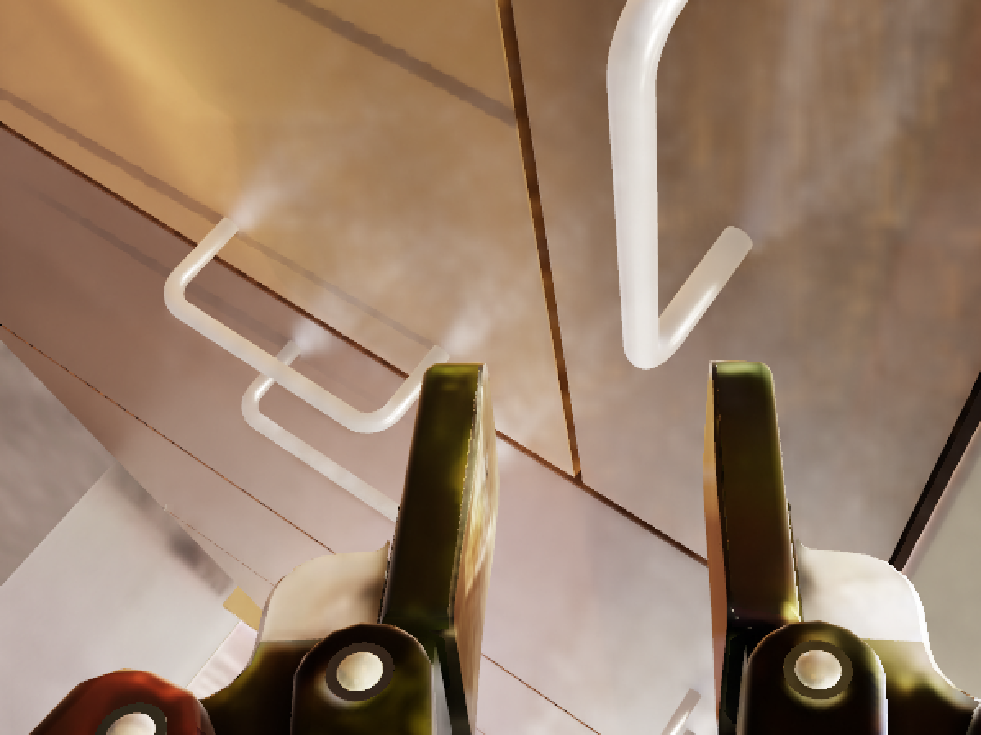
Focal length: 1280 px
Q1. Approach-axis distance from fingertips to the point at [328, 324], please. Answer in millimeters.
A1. Roughly 268mm

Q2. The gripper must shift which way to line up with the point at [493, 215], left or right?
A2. Left

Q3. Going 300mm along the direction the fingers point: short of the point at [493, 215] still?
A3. No

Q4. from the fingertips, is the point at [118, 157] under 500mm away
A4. Yes

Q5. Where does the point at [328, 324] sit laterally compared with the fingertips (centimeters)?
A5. 11.2cm left

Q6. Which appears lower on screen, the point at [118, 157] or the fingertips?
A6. The fingertips

